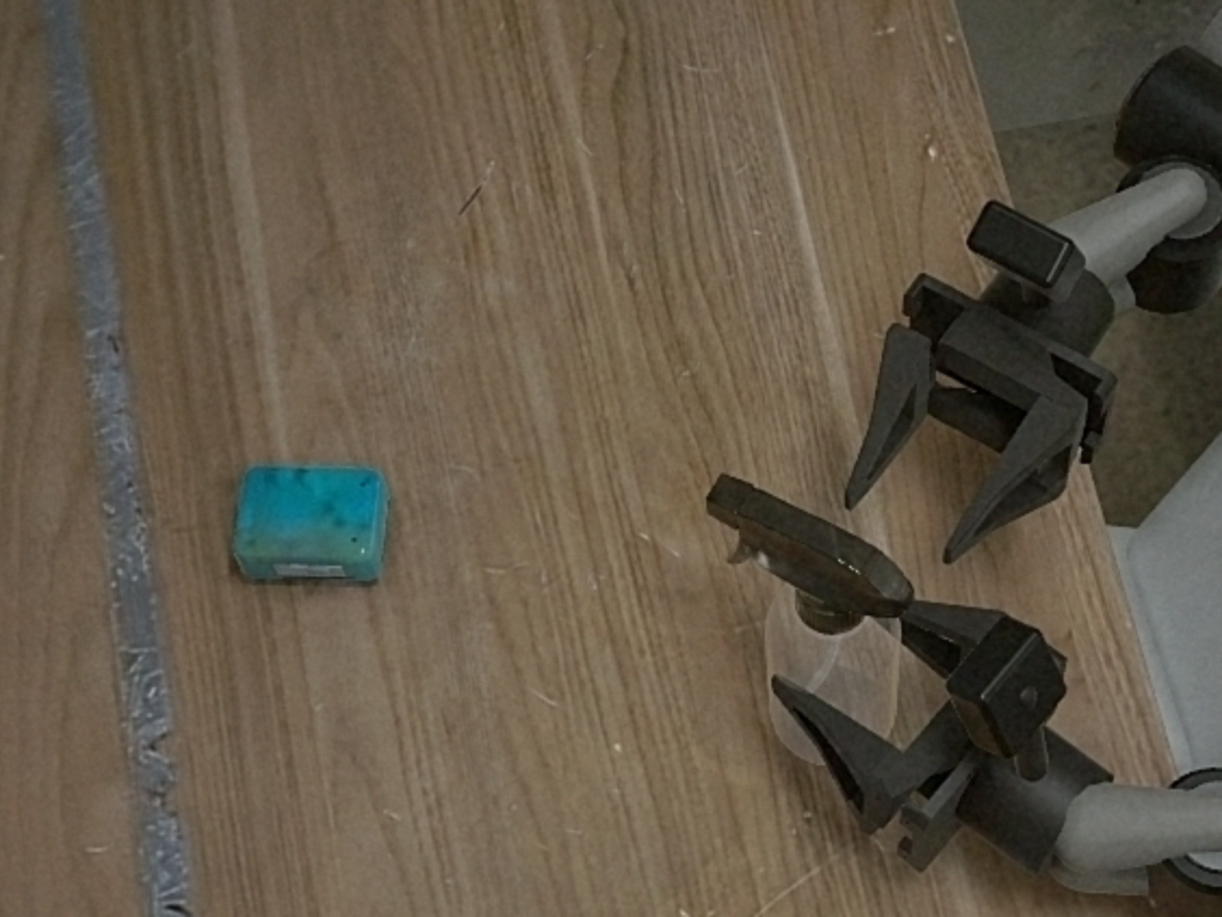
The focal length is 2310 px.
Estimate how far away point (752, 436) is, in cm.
116.7
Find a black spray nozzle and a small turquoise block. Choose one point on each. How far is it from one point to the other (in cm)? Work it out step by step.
Black spray nozzle: pixel (822, 586), depth ≈ 95.5 cm
Small turquoise block: pixel (334, 517), depth ≈ 110.3 cm
Offset in the image plane ≈ 24.2 cm
Depth offset = 110.3 − 95.5 = 14.8 cm
Straight-line distance = √(offset in the image plane² + depth offset²) = √(24.2² + 14.8²) = 28.4 cm
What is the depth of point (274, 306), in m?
1.187
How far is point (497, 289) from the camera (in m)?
1.197
